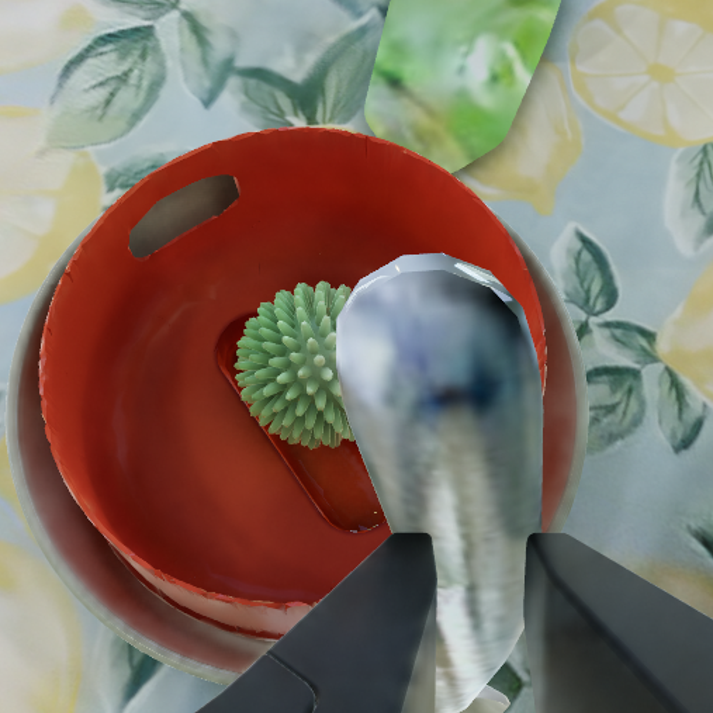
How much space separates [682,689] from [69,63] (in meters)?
0.36

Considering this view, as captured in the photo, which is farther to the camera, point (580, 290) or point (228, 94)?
point (228, 94)

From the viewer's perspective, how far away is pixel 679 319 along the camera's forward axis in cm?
33.3

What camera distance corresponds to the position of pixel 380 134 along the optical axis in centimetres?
35.5

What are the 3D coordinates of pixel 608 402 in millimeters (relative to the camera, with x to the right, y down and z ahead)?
(81, 15, 322)

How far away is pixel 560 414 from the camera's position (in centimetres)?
26.2

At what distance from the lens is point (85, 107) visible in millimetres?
365

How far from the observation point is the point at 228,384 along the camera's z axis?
0.29 m

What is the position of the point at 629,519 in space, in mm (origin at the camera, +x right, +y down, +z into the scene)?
(84, 50, 308)

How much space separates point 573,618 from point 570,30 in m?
0.34

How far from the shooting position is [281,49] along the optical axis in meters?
0.38

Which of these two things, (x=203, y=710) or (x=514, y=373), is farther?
(x=514, y=373)

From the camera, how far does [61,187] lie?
353mm

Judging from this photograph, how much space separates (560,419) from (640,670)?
0.20 m

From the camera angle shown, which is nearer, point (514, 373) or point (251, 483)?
point (514, 373)

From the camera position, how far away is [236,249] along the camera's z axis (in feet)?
0.98

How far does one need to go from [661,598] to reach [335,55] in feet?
1.05
